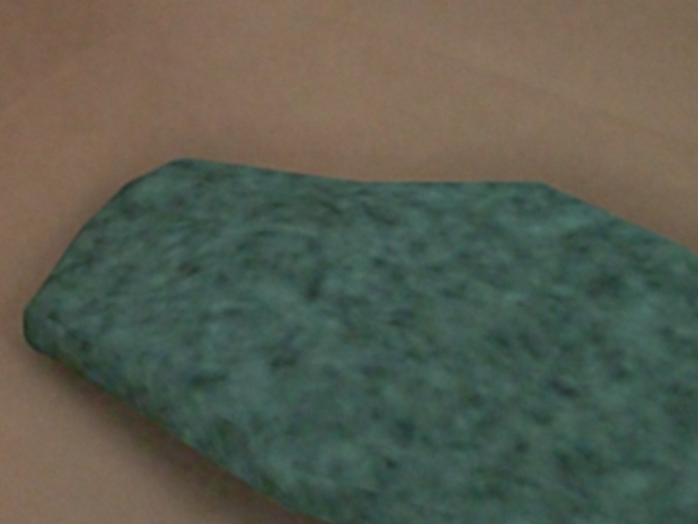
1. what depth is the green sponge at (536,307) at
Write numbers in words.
Two hundred eight millimetres.
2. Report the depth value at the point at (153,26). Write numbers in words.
Two hundred fifty-six millimetres.
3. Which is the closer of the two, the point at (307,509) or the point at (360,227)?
The point at (307,509).
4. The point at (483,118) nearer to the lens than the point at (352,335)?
No.
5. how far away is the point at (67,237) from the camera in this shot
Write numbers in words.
Two hundred thirty-one millimetres.
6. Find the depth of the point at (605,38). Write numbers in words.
Two hundred forty-five millimetres.
